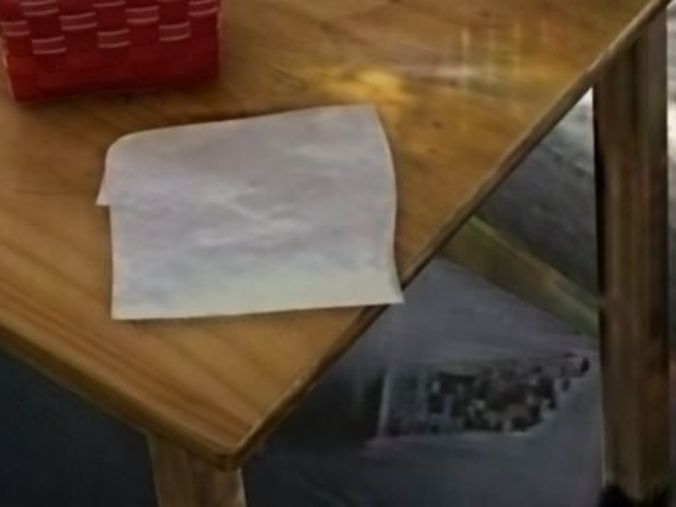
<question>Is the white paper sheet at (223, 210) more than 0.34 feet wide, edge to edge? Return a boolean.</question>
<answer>true</answer>
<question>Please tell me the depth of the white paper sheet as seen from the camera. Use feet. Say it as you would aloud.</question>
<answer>six feet</answer>
